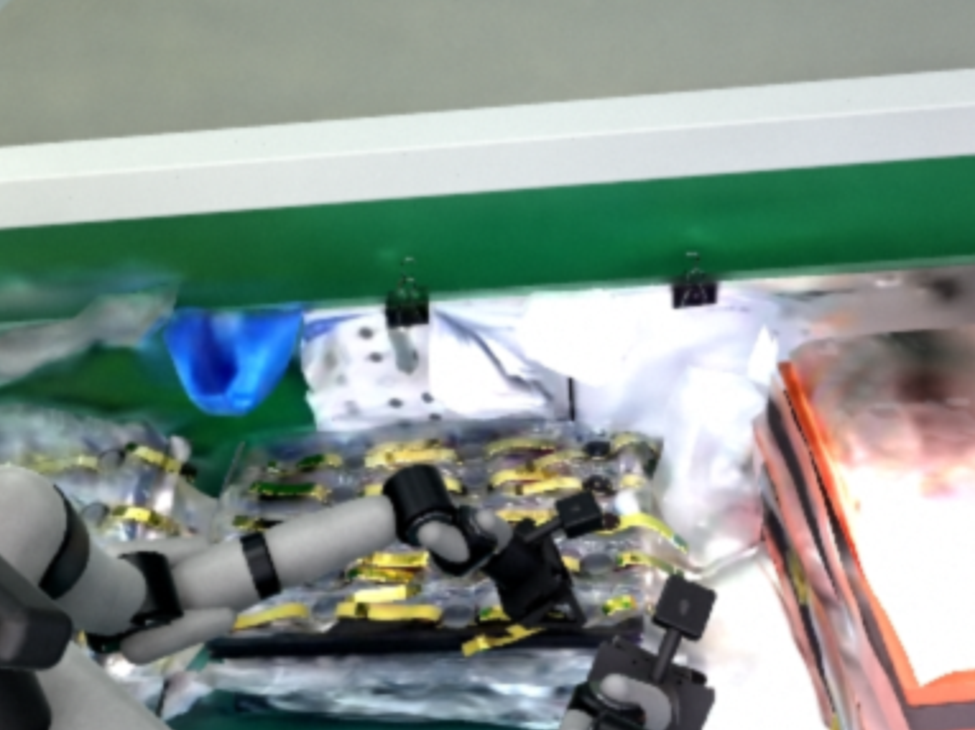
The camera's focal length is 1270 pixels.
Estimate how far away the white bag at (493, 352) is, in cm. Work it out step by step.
True span ≈ 14.1 cm
Edge pixels: (491, 418), (495, 306)
Span in the image = √((495 - 491)² + (418 - 306)²) = 112 px
Distance = focal length · true span / span in the image = 1270 · 14.1 / 112 = 159.9 cm
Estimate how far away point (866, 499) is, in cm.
123.9
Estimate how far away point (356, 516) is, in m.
1.209
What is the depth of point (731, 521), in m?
1.536
